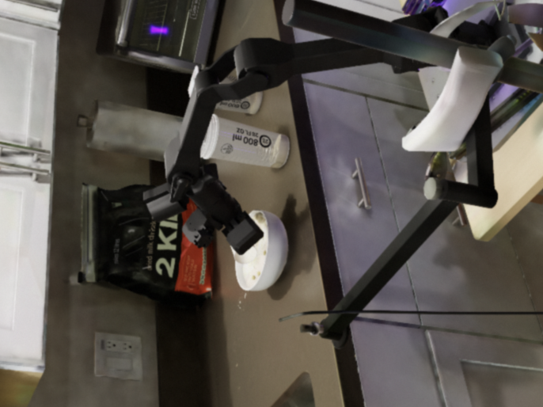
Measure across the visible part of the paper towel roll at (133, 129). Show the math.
Physical span ≈ 12.7 cm
Endpoints: (128, 155), (138, 107)
Span in the image = sqrt((138 - 128)^2 + (155 - 107)^2) = 49 px
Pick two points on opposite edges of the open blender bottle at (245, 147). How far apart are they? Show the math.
Physical span ≈ 7.8 cm
Endpoints: (241, 163), (252, 126)
Span in the image = sqrt((252 - 241)^2 + (163 - 126)^2) = 39 px
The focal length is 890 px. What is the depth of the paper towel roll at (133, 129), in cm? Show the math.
Depth = focal length * physical span / span in the image = 890 * 12.7 / 49 = 230.7 cm
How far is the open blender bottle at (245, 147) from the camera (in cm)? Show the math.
Depth = focal length * physical span / span in the image = 890 * 7.8 / 39 = 178.0 cm
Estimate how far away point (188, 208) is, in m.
2.185
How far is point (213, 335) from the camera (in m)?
2.102
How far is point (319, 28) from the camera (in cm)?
100.3
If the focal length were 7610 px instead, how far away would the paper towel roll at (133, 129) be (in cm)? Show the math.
Depth = focal length * physical span / span in the image = 7610 * 12.7 / 49 = 1972.4 cm
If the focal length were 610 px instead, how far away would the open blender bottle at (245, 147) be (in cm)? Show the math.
Depth = focal length * physical span / span in the image = 610 * 7.8 / 39 = 122.0 cm
